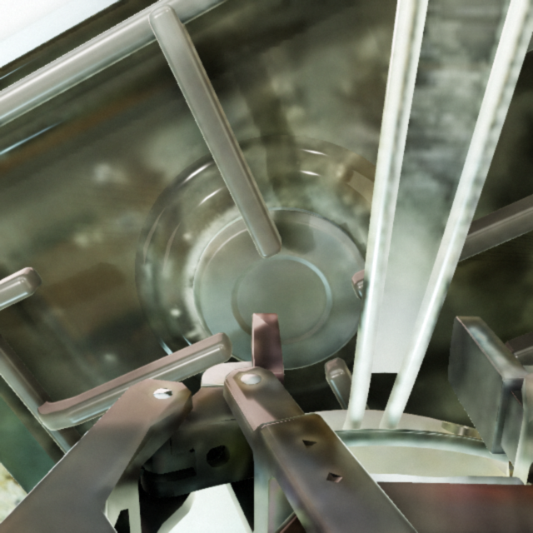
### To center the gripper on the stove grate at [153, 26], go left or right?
left

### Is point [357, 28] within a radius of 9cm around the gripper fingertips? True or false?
false

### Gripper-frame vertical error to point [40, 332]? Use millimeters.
down by 40mm

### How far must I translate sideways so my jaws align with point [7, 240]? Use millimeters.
left by 147mm

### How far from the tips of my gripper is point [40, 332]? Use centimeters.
17.0cm

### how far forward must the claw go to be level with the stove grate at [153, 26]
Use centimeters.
3.9cm

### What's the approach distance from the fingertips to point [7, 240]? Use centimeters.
9.2cm

